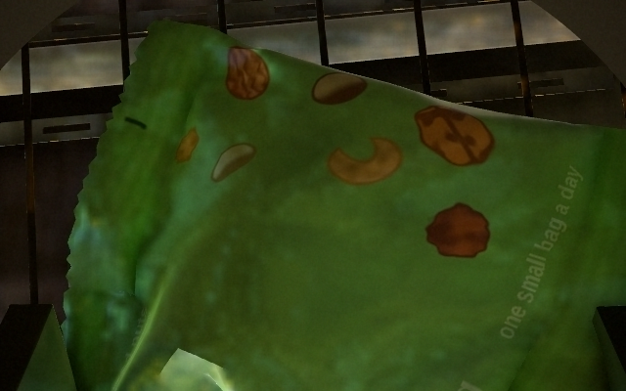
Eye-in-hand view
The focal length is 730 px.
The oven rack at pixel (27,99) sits 14.5 centimetres from the camera.
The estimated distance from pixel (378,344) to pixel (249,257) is 2.3 centimetres.
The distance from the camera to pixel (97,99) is 18.8 centimetres.
